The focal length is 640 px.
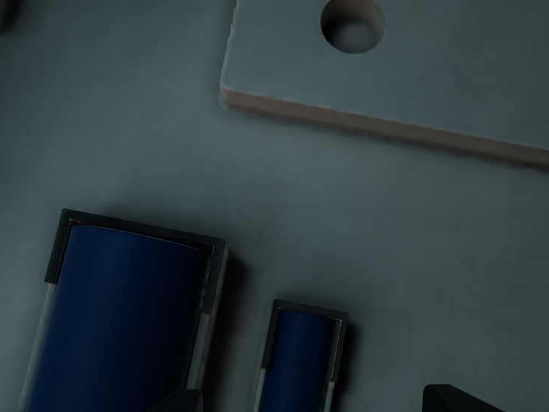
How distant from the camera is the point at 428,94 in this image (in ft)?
0.539

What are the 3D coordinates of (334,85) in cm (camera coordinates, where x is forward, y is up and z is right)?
(16.4, 3.1, 1.5)

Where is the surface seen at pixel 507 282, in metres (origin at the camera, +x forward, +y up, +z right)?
(0.170, -0.020, 0.061)

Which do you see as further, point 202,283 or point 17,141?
point 17,141

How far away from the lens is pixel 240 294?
0.168 metres

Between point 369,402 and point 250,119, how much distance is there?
0.081m

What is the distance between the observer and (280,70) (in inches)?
6.48

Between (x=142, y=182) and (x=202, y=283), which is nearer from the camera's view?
(x=202, y=283)

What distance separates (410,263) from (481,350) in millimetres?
28

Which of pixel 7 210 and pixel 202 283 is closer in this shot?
pixel 202 283

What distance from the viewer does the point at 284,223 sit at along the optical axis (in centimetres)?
17.2

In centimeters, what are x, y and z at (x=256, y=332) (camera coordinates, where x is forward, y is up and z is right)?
(16.6, -3.3, -0.5)

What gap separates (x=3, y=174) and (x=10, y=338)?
4.3cm

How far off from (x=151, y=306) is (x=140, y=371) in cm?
1.4

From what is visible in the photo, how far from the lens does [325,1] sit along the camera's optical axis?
168 mm

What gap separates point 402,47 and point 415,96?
0.014 m

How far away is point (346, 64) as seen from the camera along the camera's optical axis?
0.542ft

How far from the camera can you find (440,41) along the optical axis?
16.7 cm

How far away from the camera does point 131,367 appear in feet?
0.438

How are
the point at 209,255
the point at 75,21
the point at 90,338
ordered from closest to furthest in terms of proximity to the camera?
the point at 90,338, the point at 209,255, the point at 75,21

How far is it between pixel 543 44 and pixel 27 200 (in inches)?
5.57

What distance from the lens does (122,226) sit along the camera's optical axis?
0.492 ft

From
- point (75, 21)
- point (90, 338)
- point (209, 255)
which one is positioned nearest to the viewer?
point (90, 338)
